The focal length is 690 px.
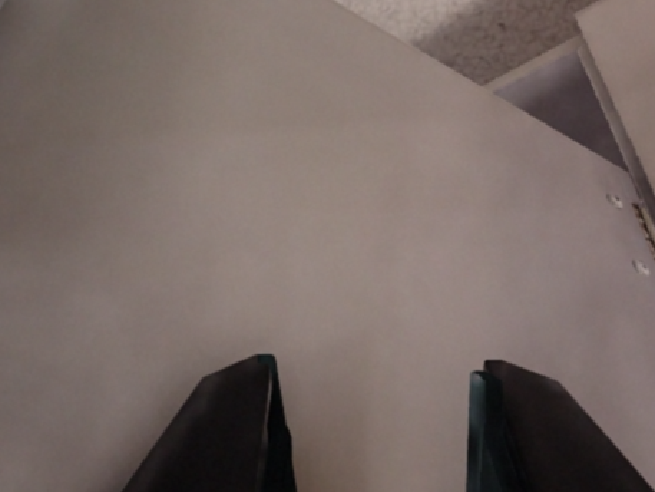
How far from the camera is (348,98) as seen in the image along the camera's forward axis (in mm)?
181

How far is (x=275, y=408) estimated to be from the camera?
82 mm

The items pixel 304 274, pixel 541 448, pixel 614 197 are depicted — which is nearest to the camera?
pixel 541 448

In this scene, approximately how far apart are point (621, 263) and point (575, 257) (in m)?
0.023

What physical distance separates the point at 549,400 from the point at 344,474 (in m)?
0.042

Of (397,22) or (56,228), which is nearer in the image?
(56,228)

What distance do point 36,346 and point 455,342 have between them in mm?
81

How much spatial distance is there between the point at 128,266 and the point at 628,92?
0.768 feet

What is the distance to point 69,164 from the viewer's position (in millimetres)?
118

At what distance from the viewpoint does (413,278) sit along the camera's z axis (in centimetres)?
14.9

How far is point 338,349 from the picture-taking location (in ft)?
0.410

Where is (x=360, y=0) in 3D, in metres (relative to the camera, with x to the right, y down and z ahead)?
(0.021, -0.157, 0.437)

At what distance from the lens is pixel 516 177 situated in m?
0.204

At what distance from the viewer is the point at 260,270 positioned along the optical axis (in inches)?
4.98

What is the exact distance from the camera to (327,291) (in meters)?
0.132

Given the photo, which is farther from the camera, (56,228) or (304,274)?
(304,274)

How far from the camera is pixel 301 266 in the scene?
0.436ft

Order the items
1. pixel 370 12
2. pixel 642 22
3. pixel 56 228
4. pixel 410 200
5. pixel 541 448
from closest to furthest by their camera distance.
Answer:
pixel 541 448, pixel 56 228, pixel 410 200, pixel 642 22, pixel 370 12

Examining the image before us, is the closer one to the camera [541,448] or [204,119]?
[541,448]

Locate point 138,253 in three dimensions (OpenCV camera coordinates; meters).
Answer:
(-0.031, 0.001, 0.115)

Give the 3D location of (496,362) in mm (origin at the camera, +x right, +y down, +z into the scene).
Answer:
(21, 15, 87)

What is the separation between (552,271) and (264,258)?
0.089 metres

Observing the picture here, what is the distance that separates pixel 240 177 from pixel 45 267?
46mm
